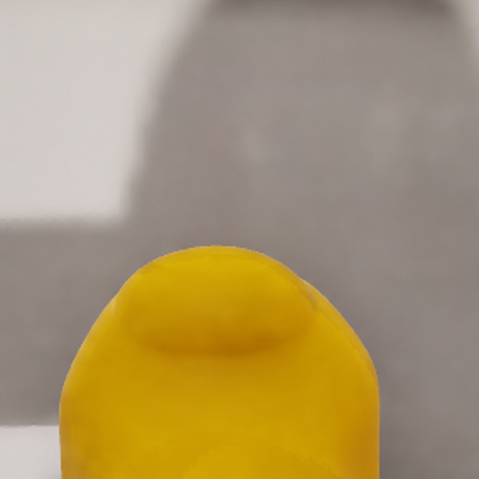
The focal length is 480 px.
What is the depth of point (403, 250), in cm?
14.4
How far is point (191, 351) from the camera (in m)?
0.080
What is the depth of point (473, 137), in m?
0.147
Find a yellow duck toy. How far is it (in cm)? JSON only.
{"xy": [159, 419], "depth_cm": 7.9}
